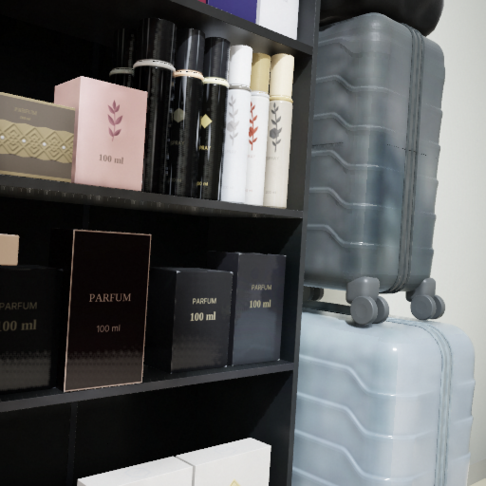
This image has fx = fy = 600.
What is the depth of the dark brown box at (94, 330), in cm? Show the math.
True span ≈ 20.1 cm
Endpoints: (91, 389), (101, 230)
Span in the image = √((101 - 91)² + (389 - 230)²) = 159 px
Depth = focal length × true span / span in the image = 600 × 20.1 / 159 = 75.8 cm
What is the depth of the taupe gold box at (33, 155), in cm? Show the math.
True span ≈ 7.1 cm
Endpoints: (31, 178), (39, 117)
Span in the image = √((39 - 31)² + (178 - 117)²) = 62 px
Depth = focal length × true span / span in the image = 600 × 7.1 / 62 = 68.7 cm
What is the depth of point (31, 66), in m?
0.944
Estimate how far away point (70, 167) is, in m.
0.729
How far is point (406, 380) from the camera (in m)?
0.935
